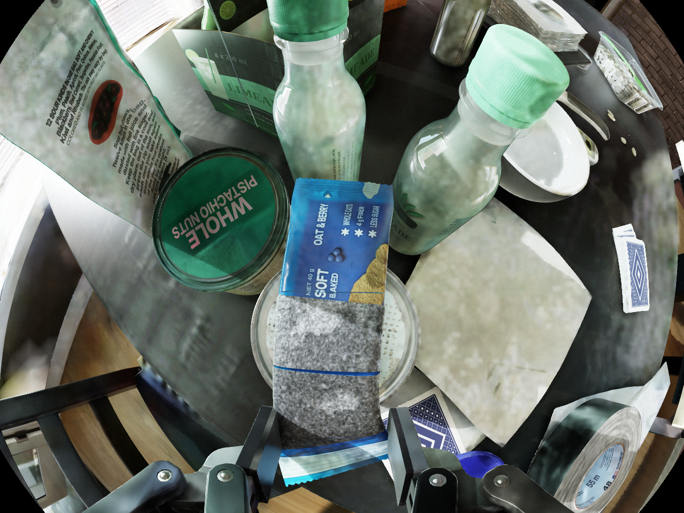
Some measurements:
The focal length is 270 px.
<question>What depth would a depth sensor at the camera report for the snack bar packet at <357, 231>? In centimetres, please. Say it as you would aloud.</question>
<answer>Eleven centimetres.</answer>
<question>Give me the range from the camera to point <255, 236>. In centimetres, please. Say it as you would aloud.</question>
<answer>Fourteen centimetres.</answer>
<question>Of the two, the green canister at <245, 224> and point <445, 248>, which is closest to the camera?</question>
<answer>The green canister at <245, 224>.</answer>
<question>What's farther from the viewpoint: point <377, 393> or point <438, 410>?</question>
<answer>Point <438, 410>.</answer>
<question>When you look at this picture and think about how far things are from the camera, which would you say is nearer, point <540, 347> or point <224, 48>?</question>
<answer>Point <224, 48>.</answer>
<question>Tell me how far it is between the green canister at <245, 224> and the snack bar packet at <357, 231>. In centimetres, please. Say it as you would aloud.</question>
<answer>Six centimetres.</answer>
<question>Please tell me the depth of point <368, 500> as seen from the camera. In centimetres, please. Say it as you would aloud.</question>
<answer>Sixteen centimetres.</answer>
